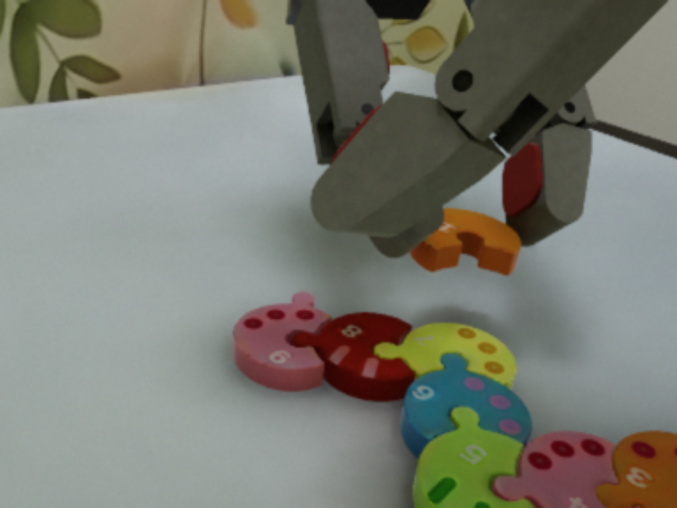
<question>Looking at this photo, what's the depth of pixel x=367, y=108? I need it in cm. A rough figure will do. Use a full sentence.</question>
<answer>Looking through the camera, pixel x=367, y=108 is about 29 cm away.</answer>
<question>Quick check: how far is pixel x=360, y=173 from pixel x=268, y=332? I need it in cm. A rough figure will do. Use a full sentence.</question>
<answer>The direct distance between pixel x=360, y=173 and pixel x=268, y=332 works out to 13 cm.</answer>
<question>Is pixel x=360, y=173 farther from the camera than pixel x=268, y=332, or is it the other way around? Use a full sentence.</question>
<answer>Ranking pixel x=360, y=173 and pixel x=268, y=332 by depth, the farther comes out as pixel x=268, y=332.</answer>
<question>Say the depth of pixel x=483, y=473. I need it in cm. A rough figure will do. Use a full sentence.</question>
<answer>Pixel x=483, y=473 appears at a camera distance of 24 cm.</answer>
